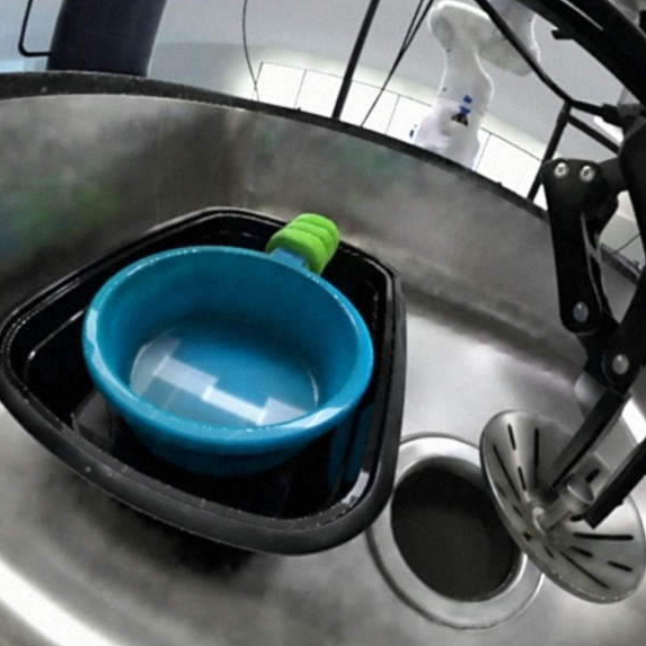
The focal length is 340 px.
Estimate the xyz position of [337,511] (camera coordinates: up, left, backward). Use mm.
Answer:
(-49, -4, -78)

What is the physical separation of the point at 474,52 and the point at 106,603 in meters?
0.839

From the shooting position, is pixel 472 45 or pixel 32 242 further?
pixel 472 45

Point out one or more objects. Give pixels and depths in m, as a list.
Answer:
- bright blue saucepan (220,339): 0.175 m
- dark blue mug (118,40): 0.147 m

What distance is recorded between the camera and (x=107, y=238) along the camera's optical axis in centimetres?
18.1

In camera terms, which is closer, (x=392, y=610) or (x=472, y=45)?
(x=392, y=610)

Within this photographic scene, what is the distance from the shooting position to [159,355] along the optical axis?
0.153 meters

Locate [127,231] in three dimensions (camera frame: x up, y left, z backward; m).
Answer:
(0.065, 0.133, -0.200)

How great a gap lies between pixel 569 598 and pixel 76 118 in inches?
14.40

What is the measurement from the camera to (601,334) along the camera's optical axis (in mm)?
79

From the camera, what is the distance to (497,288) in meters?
0.356

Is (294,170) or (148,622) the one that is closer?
(148,622)

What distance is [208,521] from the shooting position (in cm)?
6.2

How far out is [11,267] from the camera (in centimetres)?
11.3

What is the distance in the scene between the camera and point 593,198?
77mm

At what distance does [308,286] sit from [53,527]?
15.9 centimetres

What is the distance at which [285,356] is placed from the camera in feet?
0.590

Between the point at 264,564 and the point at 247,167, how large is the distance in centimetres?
35.1
